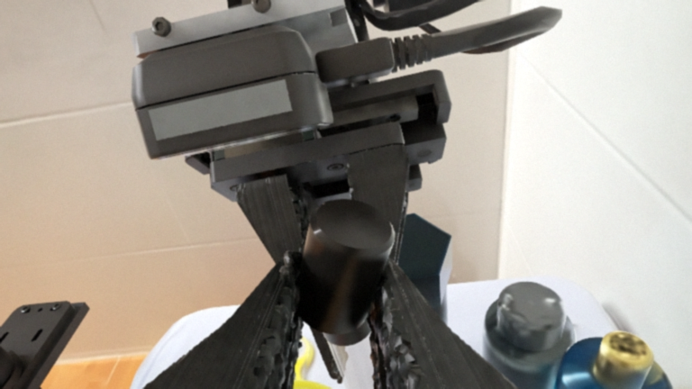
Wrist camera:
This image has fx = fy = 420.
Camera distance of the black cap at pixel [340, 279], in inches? 3.3
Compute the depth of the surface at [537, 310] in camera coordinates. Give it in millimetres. 285
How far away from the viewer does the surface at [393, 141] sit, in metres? 0.143
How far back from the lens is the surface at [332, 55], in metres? 0.100
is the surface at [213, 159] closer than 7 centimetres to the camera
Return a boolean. false
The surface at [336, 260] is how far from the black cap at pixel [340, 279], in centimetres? 0.5
